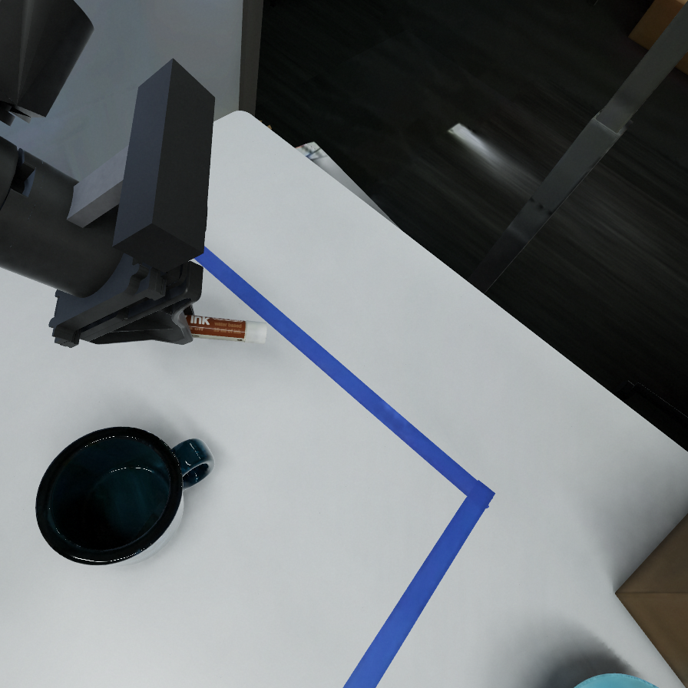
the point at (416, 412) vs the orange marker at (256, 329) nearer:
The orange marker at (256, 329).
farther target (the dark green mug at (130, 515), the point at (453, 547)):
The point at (453, 547).
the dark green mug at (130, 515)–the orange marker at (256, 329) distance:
218 mm.
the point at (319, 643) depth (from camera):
423 mm.
